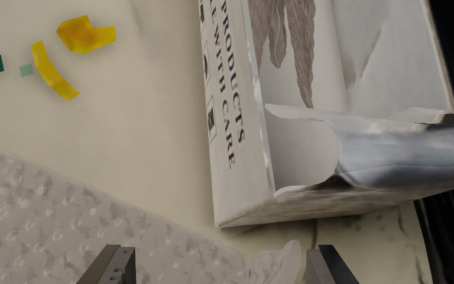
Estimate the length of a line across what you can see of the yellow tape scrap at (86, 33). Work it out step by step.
True span: about 3.0 cm
Edge pixels: (62, 40), (114, 26)
Apparent span = sqrt((114 - 62)^2 + (40 - 26)^2) = 54 px
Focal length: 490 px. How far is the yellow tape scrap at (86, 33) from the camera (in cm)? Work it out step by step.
Distance from the camera = focal length * true span / apparent span = 490 * 3.0 / 54 = 27.2 cm
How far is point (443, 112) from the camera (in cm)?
20.1
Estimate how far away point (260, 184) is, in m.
0.186
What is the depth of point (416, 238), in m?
0.299
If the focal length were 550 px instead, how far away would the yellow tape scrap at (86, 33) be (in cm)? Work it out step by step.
Distance from the camera = focal length * true span / apparent span = 550 * 3.0 / 54 = 30.6 cm
